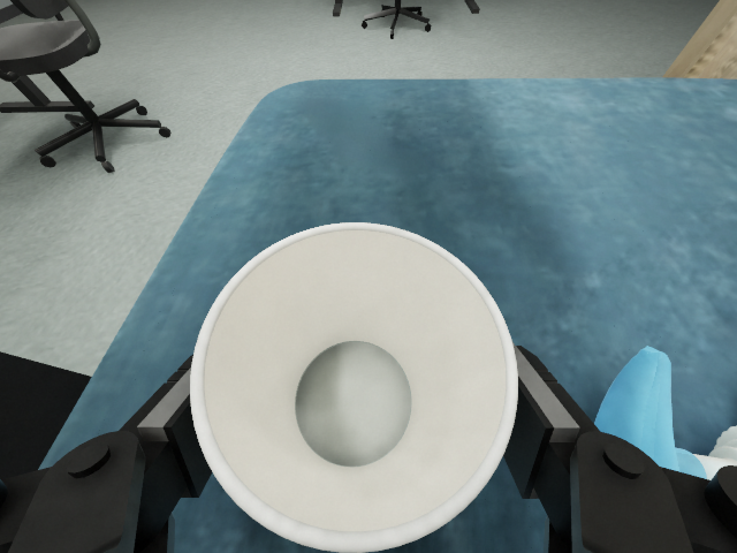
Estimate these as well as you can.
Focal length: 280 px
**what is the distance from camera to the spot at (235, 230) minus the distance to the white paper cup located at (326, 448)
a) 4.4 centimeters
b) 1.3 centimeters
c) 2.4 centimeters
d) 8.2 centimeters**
d

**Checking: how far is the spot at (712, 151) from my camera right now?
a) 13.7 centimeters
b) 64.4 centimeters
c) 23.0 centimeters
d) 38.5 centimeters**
c

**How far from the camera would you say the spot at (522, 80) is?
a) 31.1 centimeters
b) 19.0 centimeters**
a

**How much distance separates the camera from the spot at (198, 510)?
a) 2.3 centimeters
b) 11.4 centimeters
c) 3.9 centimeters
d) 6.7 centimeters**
b

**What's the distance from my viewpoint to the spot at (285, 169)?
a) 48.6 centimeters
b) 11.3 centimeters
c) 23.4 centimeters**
c

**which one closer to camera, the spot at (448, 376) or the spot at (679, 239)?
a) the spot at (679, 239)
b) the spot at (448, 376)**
b

